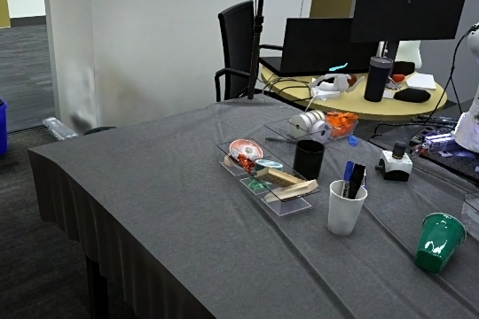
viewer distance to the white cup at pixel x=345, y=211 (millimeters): 1120
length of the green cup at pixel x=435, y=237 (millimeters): 143
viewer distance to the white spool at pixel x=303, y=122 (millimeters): 1574
